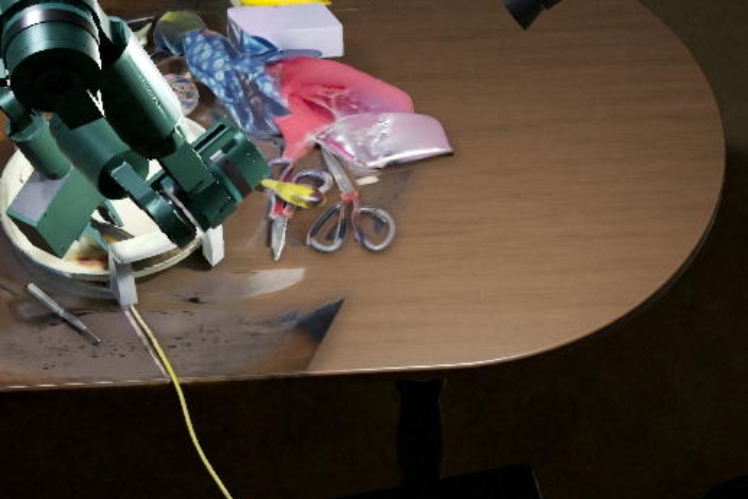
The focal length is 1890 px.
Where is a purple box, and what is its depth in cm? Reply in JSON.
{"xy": [284, 33], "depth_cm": 247.0}
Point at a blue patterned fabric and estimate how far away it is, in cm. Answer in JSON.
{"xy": [266, 107], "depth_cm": 243.9}
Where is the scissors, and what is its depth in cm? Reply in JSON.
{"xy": [279, 232], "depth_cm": 237.0}
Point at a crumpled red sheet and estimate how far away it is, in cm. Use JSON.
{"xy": [313, 78], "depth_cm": 245.3}
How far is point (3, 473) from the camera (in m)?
3.047
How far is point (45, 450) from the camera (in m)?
3.078
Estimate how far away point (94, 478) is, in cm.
304.5
